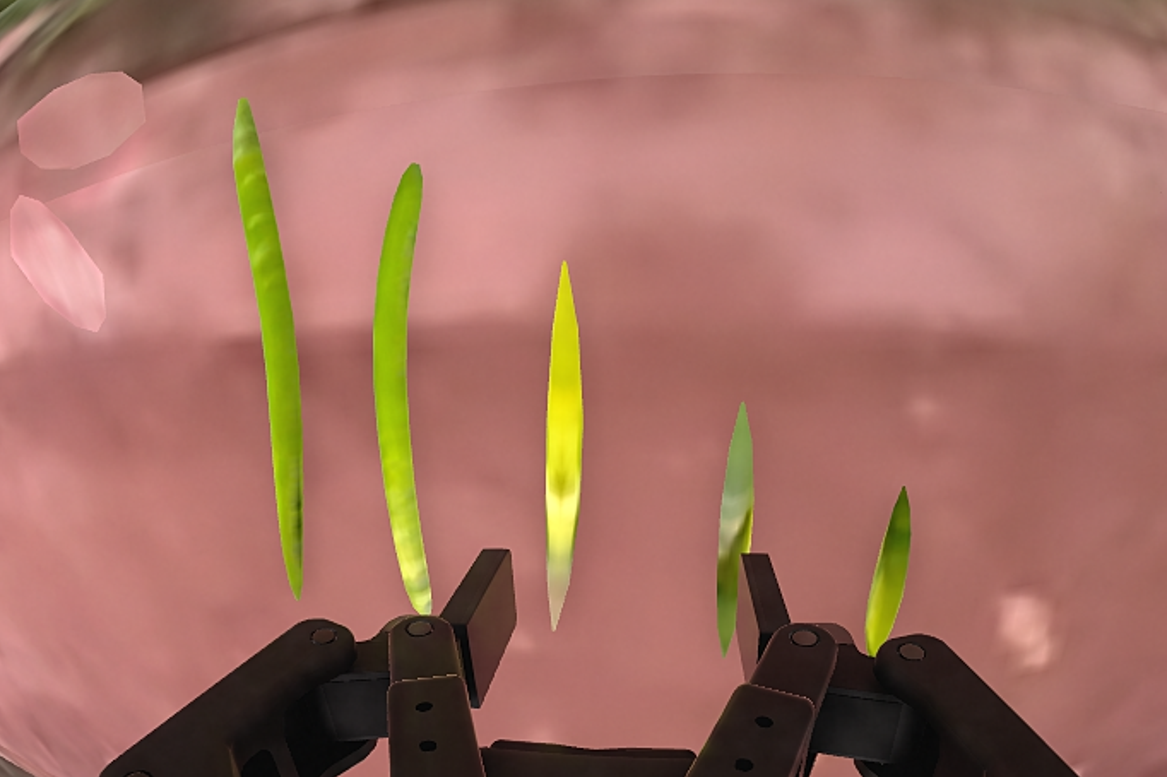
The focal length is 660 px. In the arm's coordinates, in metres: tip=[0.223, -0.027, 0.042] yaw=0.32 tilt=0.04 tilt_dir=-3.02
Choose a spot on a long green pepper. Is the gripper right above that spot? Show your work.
Long green pepper: at (266, 260)
Spot straight below the gripper: (645, 494)
Offset right in the image ≈ -0.135 m
Offset up in the image ≈ 0.085 m
Image right, in the arm's axes = (cos(yaw), sin(yaw)) = (cos(0.32), sin(0.32)) = (0.949, 0.315)
Image up, in the arm's axes = (-sin(yaw), cos(yaw)) = (-0.315, 0.949)
Move = offset right × image right + offset up × image up = -0.135 × (0.949, 0.315) + 0.085 × (-0.315, 0.949) = (-0.155, 0.038) m
Goal = tip + move = (0.223, -0.027) + (-0.155, 0.038) = (0.068, 0.011) m
Distance to move = √((-0.155)² + 0.038²) = 0.160 m
Lined up (within 0.02 m)? 0.160 ≥ 0.02, so no
